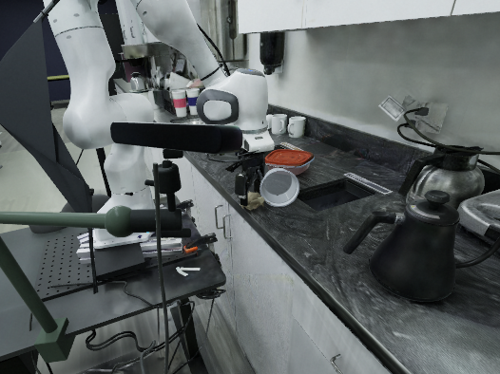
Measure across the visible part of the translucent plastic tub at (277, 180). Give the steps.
Real span: about 11.7 cm
Opposite edges: (262, 179), (296, 196)
Span in pixels = sqrt((296 - 262)^2 + (196 - 179)^2) = 38 px
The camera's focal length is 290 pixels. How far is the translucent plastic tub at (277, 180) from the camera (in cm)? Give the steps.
Distance from the camera = focal length * real span / span in pixels = 290 * 11.7 / 38 = 89.3 cm
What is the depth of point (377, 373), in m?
0.513
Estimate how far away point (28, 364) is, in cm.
75.2
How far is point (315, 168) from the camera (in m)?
1.113
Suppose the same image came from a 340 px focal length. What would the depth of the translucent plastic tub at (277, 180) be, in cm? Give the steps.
Distance from the camera = focal length * real span / span in pixels = 340 * 11.7 / 38 = 104.7 cm
